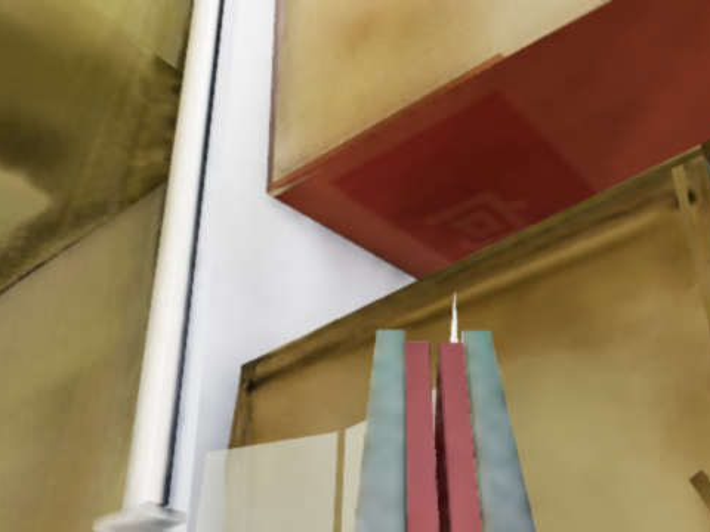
Give the depth of the spot at (564, 288) relative to the camera. Measure in centimetres. Return JSON.
Answer:
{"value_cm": 15.6}
Is the spot at (522, 198) more remote from the camera than the spot at (466, 34)? Return JSON.
Answer:
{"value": true}
camera-to-spot at (379, 253) minus camera-to-spot at (658, 31)? Measure in centimetres. Return JSON.
Answer:
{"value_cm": 9.6}
Find the distance between the spot at (296, 285) and the camera. Measure in centimetres. Return JSON.
Answer:
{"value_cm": 26.4}
Camera-to-spot at (434, 107) range? Measure in centimetres. Return JSON.
Answer:
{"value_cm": 23.2}
